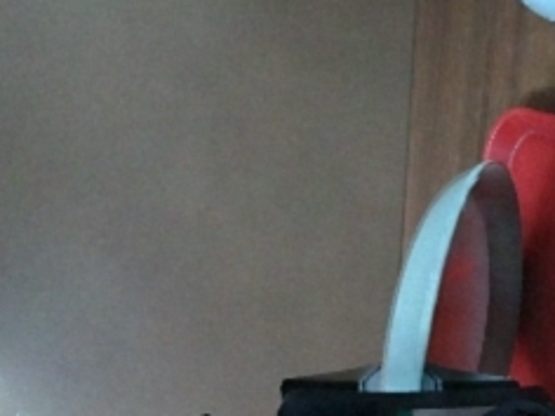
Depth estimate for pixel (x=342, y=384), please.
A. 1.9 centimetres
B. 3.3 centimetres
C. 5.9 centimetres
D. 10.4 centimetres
D

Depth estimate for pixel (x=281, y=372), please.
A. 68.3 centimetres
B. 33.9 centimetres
A

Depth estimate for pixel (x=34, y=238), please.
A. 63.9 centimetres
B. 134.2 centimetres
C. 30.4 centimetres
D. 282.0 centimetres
A

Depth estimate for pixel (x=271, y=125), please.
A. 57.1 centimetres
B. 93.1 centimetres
A

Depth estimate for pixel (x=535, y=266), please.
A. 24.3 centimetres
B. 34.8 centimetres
A

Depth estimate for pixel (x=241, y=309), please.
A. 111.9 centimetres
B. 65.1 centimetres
B

